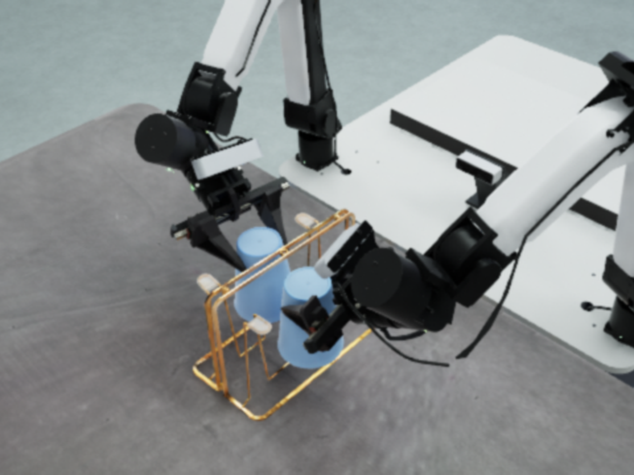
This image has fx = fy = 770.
* **which nearer pixel [93, 362] vs the gold wire cup rack at [263, 327]:** gold wire cup rack at [263, 327]
* **pixel [235, 354] camera depth (millimetres):** 1027
* **camera range to pixel [307, 393] (millimetres):** 975
* **distance between pixel [307, 393] and pixel [198, 239] (millimetres):** 238
* **distance camera to pixel [131, 205] (millimetres):** 1273
